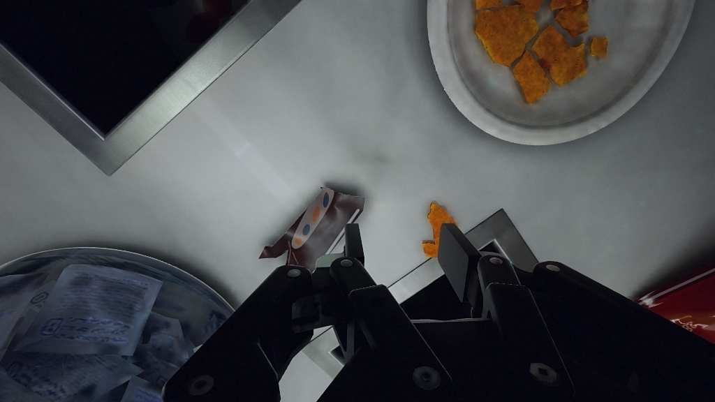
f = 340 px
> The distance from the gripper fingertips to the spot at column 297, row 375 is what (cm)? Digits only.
17.6
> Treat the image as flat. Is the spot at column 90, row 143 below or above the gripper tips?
above
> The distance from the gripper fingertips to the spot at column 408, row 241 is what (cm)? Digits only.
7.4
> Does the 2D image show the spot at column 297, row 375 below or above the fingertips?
below
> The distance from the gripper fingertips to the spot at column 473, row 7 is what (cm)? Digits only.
14.0
